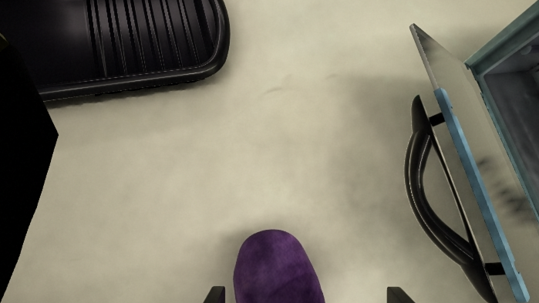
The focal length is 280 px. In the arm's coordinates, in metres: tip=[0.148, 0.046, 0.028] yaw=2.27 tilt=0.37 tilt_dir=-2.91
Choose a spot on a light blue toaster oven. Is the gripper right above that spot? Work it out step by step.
Light blue toaster oven: pixel (532, 63)
Spot straight below the gripper: (297, 289)
Offset right in the image ≈ 0.269 m
Offset up in the image ≈ 0.218 m
Image right, in the arm's axes = (cos(yaw), sin(yaw)) = (cos(2.27), sin(2.27)) = (-0.644, 0.765)
Image up, in the arm's axes = (-sin(yaw), cos(yaw)) = (-0.765, -0.644)
Move = offset right × image right + offset up × image up = 0.269 × (-0.644, 0.765) + 0.218 × (-0.765, -0.644) = (-0.340, 0.065) m
New position = tip + move = (0.148, 0.046) + (-0.340, 0.065) = (-0.192, 0.111) m
Distance to move = √((-0.340)² + 0.065²) = 0.346 m
Lined up (within 0.02 m)? 0.346 ≥ 0.02, so no
